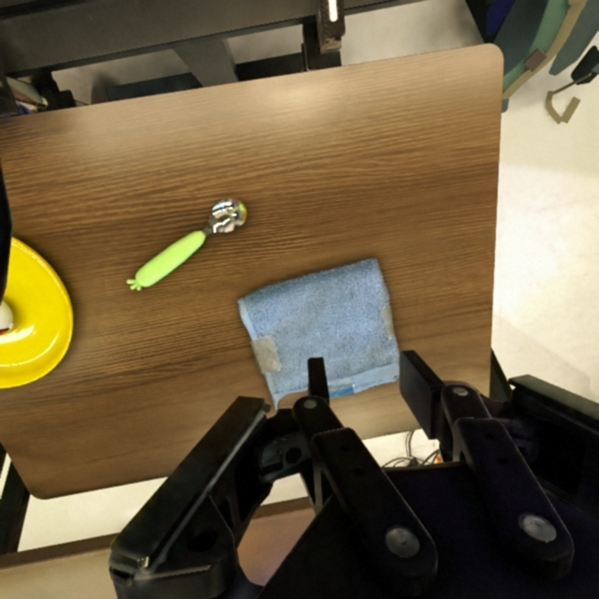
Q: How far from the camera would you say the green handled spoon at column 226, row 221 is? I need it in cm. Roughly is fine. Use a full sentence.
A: The z-distance from the camera to the green handled spoon at column 226, row 221 is 38 centimeters.
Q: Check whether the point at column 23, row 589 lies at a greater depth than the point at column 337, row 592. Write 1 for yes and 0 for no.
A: 1
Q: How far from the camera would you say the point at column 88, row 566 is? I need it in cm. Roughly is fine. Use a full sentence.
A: Seen from the camera, the point at column 88, row 566 lies at a depth of 36 centimeters.
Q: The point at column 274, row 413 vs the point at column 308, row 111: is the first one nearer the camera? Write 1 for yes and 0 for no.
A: 0
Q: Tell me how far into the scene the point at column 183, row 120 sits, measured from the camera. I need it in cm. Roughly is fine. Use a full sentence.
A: The point at column 183, row 120 has a depth from the camera of 35 centimeters.
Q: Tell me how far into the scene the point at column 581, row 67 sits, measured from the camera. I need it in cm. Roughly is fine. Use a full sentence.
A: The camera sees the point at column 581, row 67 at a depth of 89 centimeters.
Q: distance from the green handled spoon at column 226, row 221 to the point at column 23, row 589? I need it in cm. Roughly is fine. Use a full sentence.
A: The vector from the green handled spoon at column 226, row 221 to the point at column 23, row 589 has a length of 42 centimeters.
